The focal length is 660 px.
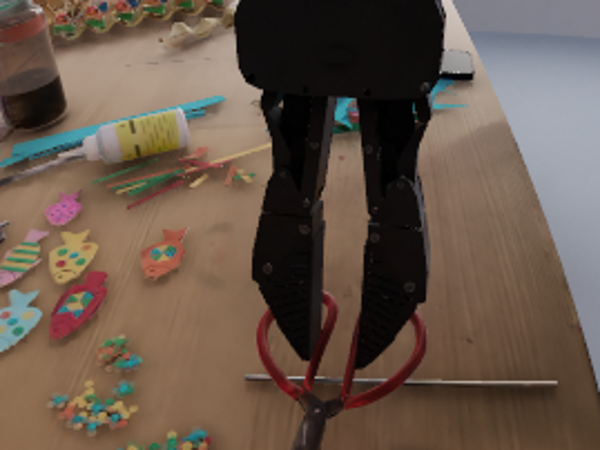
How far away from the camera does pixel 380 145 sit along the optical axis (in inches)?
10.93

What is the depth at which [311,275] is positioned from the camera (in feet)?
0.99

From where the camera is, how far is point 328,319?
34.2 cm

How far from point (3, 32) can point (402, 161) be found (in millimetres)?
540

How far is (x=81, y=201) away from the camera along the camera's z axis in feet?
1.90

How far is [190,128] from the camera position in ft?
2.23

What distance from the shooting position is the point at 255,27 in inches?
9.82

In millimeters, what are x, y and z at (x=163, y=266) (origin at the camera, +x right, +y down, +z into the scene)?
(-103, 31, 490)

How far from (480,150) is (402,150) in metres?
0.36

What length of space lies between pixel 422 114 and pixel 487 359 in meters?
0.20

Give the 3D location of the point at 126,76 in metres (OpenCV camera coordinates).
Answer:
(-0.220, -0.194, 0.817)

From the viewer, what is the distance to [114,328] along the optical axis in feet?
1.45

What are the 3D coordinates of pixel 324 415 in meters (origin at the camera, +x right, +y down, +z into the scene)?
(0.012, 0.086, 0.292)

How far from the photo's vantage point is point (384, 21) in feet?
0.78

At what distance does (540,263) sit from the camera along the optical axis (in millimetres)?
477
